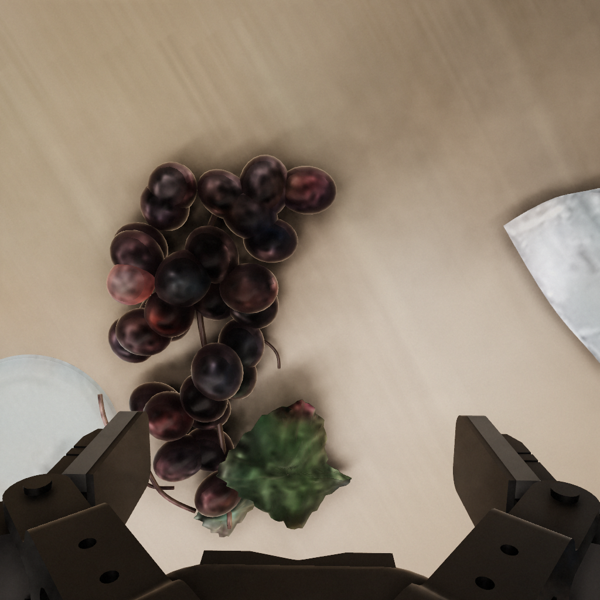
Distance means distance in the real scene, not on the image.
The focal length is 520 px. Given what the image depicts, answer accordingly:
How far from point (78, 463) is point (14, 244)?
0.15m

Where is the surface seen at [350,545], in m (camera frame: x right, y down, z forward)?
(0.024, 0.116, 0.244)

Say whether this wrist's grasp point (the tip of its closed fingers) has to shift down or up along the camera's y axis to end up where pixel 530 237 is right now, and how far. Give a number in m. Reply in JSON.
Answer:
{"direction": "up", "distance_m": 0.065}

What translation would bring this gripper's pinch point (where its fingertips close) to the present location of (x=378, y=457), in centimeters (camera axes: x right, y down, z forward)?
(3.5, 3.3, 8.6)

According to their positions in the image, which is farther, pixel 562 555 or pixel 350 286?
pixel 350 286

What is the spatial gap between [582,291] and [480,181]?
0.203 feet

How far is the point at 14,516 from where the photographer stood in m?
0.09

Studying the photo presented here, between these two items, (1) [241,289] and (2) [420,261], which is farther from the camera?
(2) [420,261]

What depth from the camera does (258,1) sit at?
0.21 m

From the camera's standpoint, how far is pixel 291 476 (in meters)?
0.21

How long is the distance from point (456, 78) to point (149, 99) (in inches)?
4.96

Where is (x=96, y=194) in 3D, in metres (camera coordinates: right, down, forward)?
(-0.087, -0.045, 0.220)

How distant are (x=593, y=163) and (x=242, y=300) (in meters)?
0.16

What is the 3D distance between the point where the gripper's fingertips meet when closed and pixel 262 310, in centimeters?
6.8

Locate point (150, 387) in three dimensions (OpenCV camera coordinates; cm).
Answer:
(-6.3, 3.7, 21.8)

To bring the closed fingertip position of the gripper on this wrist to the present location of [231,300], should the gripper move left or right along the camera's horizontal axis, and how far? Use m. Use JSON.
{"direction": "left", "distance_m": 0.026}

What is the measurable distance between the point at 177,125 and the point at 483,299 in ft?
0.49

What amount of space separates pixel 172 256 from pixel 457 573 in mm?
148

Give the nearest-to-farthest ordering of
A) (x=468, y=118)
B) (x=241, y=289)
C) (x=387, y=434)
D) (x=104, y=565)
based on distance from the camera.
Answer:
(x=104, y=565), (x=241, y=289), (x=468, y=118), (x=387, y=434)

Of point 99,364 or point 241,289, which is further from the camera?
point 99,364

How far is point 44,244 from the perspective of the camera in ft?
0.73

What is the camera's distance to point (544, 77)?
0.21 metres

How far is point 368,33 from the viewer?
20.9 cm

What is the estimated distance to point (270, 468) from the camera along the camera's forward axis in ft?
0.69

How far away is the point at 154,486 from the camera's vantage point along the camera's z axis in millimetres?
221

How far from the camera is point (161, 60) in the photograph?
211mm

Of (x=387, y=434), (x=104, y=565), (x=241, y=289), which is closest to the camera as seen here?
(x=104, y=565)
